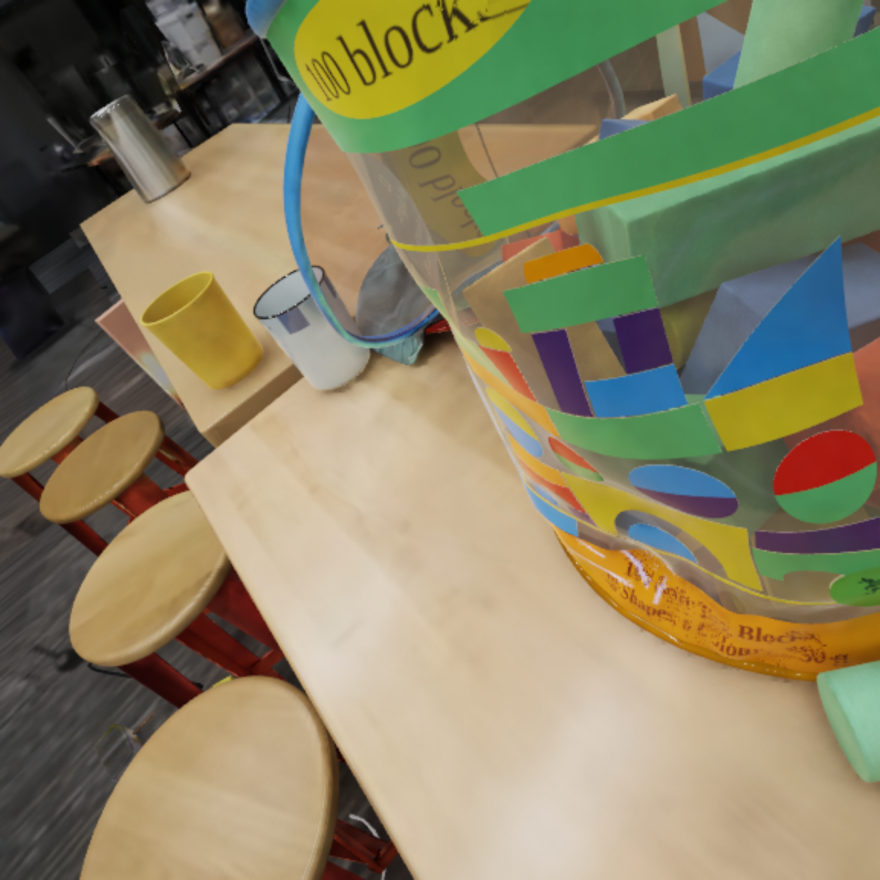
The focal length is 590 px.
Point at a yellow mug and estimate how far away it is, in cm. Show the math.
Position in the image: (199, 315)
Edge pixels: (169, 287), (234, 383)
Span in pixels = √((234 − 169)² + (383 − 287)²) = 116 px
Physical span ≈ 12.8 cm
Depth = focal length × physical span / span in pixels = 590 × 12.8 / 116 = 65.1 cm
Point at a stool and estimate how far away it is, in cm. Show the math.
Position in the image: (66, 417)
Edge pixels: (12, 481), (96, 392)
Span in pixels = √((96 − 12)² + (481 − 392)²) = 122 px
Physical span ≈ 33.4 cm
Depth = focal length × physical span / span in pixels = 590 × 33.4 / 122 = 161.5 cm
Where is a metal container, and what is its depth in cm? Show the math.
Position in the image: (145, 158)
Edge pixels: (117, 163), (161, 133)
Span in pixels = √((161 − 117)² + (163 − 133)²) = 53 px
Physical span ≈ 13.9 cm
Depth = focal length × physical span / span in pixels = 590 × 13.9 / 53 = 154.7 cm
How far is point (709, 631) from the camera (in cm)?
26.1
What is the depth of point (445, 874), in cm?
25.5
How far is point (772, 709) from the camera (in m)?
0.247
